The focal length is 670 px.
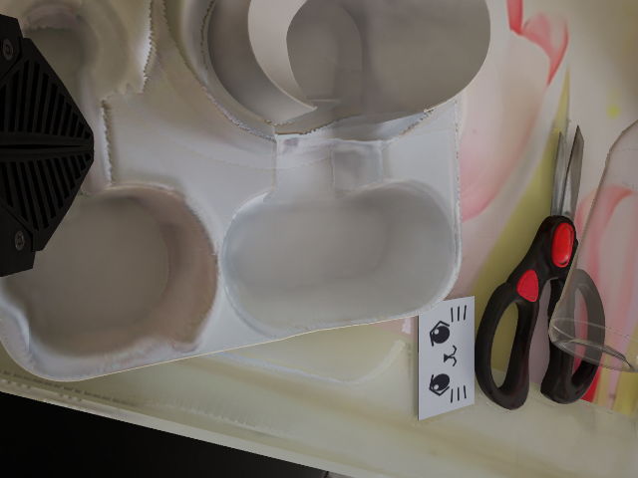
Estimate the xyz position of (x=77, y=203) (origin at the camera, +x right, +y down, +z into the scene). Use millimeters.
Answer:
(-110, -16, 304)

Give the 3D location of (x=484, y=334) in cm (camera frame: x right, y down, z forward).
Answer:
(10.1, 5.8, 40.7)

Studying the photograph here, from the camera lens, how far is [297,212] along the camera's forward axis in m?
0.35

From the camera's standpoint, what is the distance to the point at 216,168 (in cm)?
29.1

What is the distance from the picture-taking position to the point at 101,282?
0.32m

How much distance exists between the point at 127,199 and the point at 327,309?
0.371 ft

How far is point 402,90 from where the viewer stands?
0.30m

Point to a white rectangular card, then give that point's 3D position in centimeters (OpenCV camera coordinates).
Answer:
(439,325), at (7.2, 5.2, 40.1)

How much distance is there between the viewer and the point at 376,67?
1.024ft

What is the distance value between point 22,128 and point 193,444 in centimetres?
65.2

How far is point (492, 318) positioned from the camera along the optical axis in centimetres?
40.6

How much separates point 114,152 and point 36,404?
0.50 meters

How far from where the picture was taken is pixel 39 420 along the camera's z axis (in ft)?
2.24

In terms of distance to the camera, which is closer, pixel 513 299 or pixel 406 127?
pixel 406 127

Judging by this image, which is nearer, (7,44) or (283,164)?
(7,44)

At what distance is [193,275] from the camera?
1.037ft

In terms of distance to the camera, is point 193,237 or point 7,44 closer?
point 7,44

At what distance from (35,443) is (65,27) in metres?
0.53
